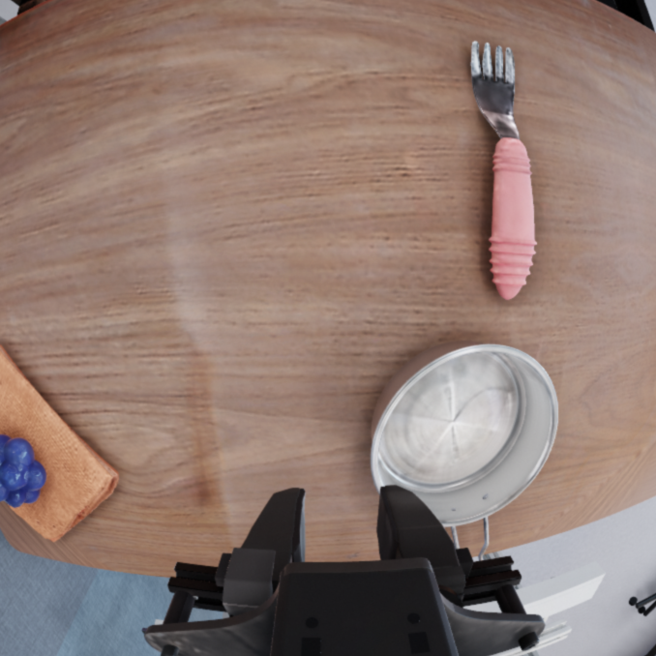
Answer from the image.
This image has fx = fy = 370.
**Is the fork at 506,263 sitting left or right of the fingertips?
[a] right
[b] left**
a

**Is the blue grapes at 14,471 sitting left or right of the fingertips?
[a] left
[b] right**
a

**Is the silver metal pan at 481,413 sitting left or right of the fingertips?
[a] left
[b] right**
b

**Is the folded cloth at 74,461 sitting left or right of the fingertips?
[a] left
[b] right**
a

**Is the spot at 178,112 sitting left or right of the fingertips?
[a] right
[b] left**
b

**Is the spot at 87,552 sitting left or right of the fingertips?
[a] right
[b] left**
b

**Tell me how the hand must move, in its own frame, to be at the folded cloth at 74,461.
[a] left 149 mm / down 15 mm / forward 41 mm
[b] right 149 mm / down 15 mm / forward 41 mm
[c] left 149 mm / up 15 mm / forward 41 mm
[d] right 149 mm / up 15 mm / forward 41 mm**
a

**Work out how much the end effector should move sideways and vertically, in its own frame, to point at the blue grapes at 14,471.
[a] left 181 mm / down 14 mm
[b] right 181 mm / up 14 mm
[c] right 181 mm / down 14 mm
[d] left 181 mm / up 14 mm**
a

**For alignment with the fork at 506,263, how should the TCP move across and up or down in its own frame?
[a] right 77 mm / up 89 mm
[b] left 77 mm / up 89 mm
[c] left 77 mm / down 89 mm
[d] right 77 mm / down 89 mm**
a

